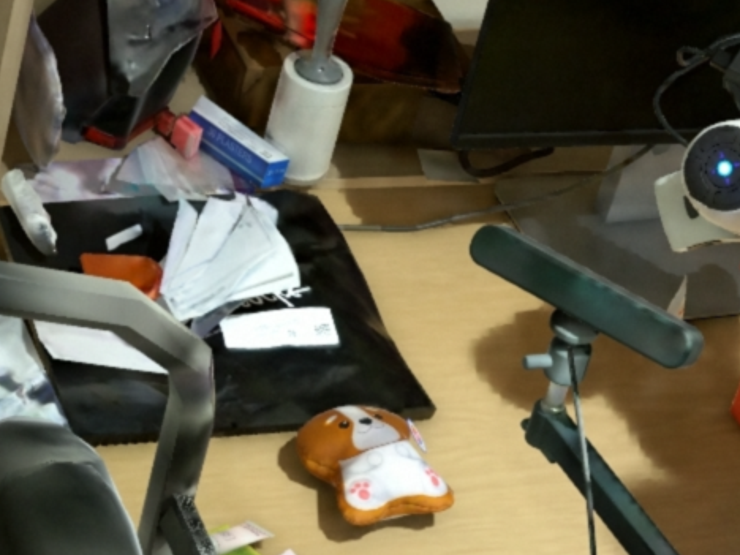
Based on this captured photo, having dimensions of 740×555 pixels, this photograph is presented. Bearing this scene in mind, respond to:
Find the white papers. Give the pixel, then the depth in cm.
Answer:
[200, 256], 290.1 cm

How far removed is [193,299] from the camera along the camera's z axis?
2.86 m

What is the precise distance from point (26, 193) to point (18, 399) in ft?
0.76

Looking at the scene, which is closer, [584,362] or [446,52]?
[584,362]

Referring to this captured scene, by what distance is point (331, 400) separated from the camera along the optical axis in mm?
2899

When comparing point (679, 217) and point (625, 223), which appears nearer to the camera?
point (679, 217)

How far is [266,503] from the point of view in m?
2.80

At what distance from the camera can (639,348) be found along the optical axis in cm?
228.3

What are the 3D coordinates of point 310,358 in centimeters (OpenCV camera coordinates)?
(-5.1, 7.0, 291.4)

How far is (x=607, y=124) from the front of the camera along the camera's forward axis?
3.02 m

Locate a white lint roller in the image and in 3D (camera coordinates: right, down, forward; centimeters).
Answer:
(313, 130), at (-5.1, -13.4, 308.8)

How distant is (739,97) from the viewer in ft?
9.29

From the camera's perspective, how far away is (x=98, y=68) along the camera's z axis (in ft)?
10.09

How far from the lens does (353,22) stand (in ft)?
10.46

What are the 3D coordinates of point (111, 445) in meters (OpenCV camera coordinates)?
(-0.215, 0.140, 2.815)

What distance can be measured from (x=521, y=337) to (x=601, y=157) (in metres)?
0.30

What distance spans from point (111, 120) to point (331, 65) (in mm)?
207

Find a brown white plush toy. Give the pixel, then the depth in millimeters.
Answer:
(380, 489), 2771 millimeters

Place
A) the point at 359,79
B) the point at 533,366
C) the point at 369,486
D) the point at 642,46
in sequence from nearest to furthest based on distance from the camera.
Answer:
the point at 533,366 < the point at 369,486 < the point at 642,46 < the point at 359,79

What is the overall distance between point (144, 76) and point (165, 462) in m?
1.43
